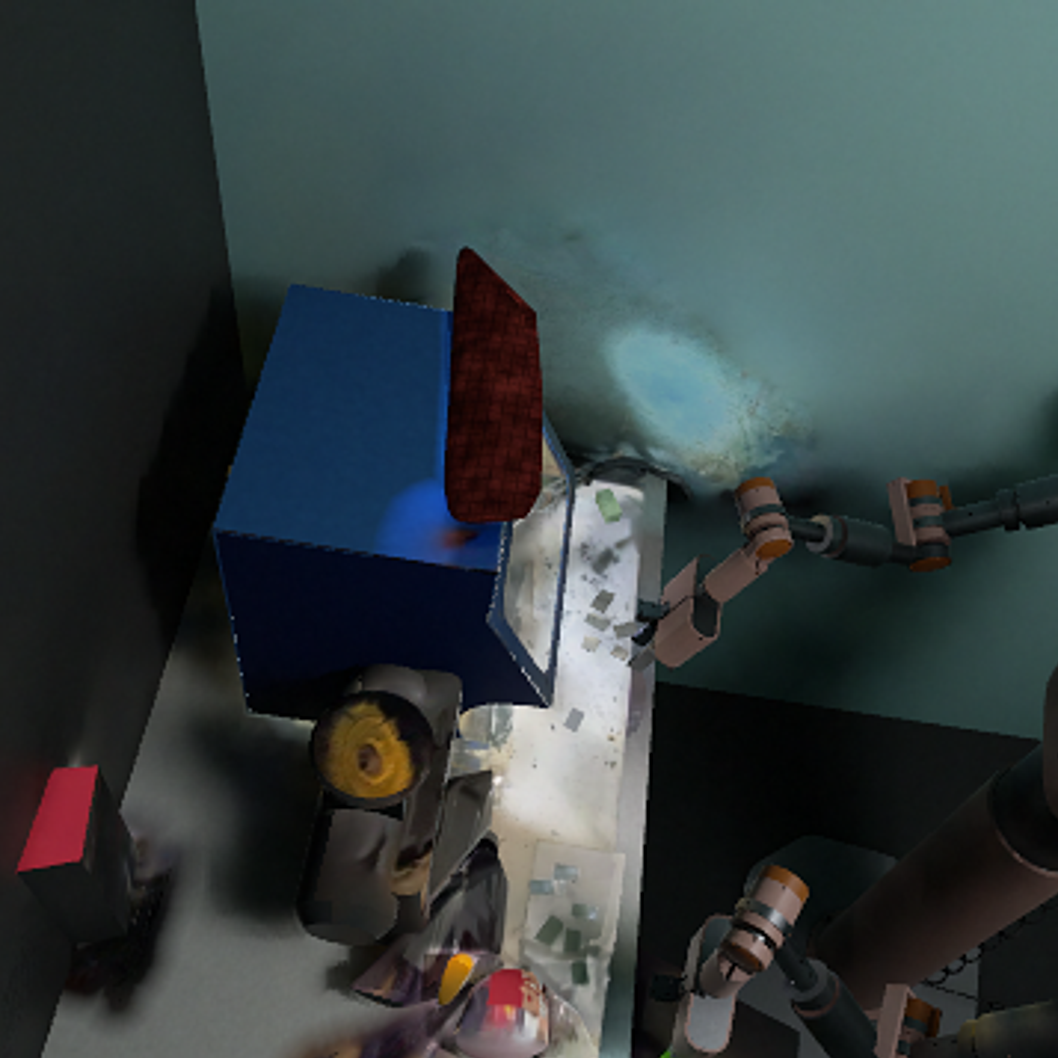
Tell me the width of the dark red slab located at (490, 312) in the real world. No need to be exact.
Answer:
0.1 m
How far does the camera sit from the dark red slab located at (490, 312)? No need to be exact.
Answer:
1.5 m
is the buffing wheel thinner than 0.31 m across
Answer yes or no.
Answer:
yes
Tell me the distance from the viewpoint to the buffing wheel. No need to be exact.
Answer:
1.3 m
